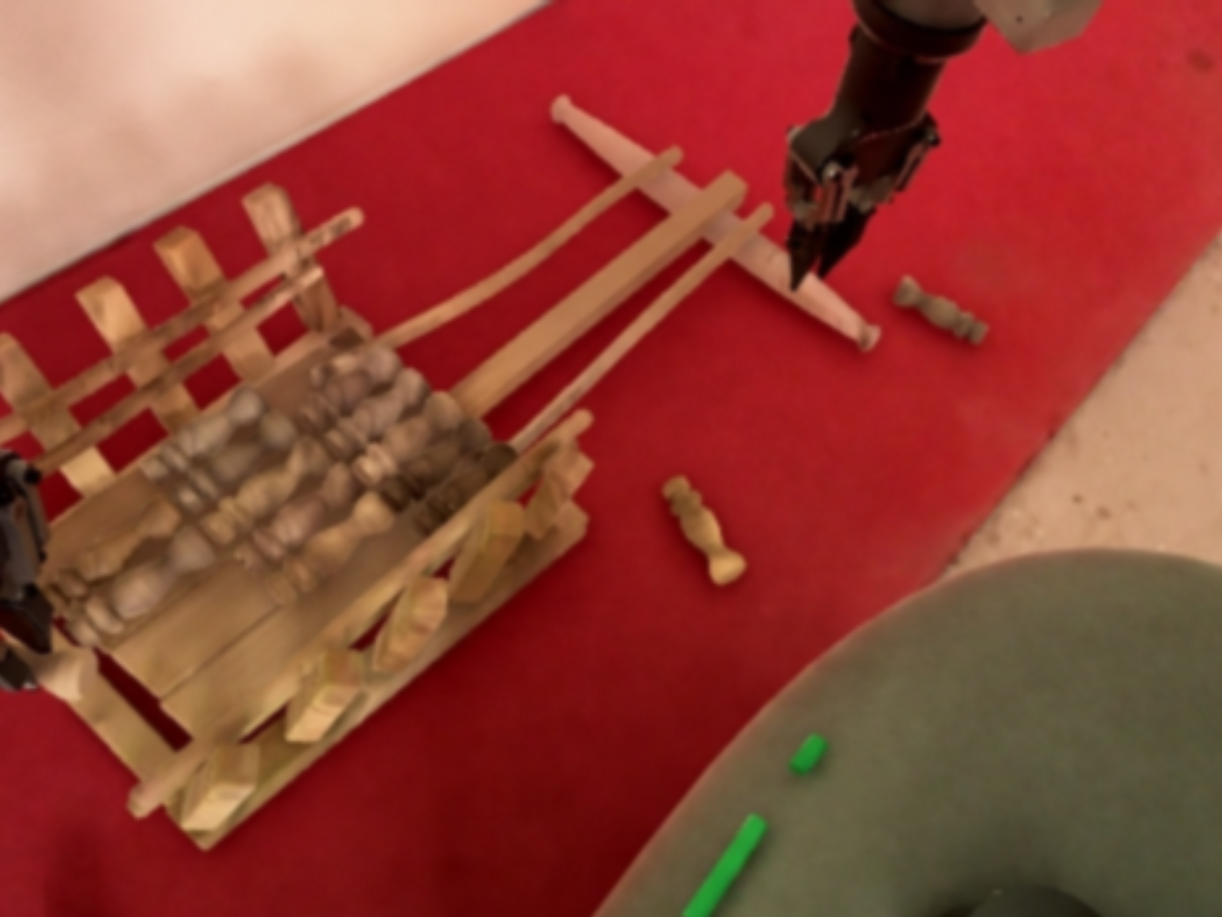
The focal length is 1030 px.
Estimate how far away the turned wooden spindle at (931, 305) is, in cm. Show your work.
Actual size ≈ 7.2 cm
Edges: (898, 288), (982, 333)
Size in the image = sqrt((982 - 898)^2 + (333 - 288)^2) = 95 px
Depth = focal length * actual size / size in the image = 1030 * 7.2 / 95 = 78.1 cm
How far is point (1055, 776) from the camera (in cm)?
36.5
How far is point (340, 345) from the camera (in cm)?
62.8
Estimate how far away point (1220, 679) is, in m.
0.398
